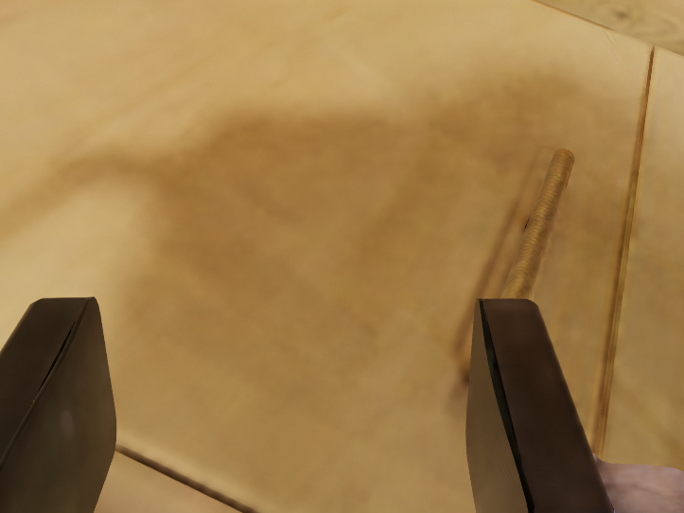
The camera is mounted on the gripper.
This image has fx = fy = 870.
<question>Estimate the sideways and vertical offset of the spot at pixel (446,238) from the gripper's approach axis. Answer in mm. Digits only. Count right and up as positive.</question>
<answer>[+49, -105]</answer>
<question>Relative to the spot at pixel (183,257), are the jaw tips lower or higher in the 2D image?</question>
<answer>lower</answer>
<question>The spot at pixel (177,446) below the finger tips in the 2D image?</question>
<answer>yes</answer>
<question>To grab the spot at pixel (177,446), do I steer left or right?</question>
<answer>left</answer>
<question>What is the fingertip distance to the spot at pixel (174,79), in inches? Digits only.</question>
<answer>14.0</answer>
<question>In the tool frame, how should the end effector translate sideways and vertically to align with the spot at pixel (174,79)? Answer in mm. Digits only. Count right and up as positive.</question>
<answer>[-81, -57]</answer>
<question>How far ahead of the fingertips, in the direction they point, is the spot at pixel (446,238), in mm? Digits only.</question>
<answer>257</answer>
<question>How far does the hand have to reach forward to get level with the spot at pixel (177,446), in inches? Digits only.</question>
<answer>4.1</answer>
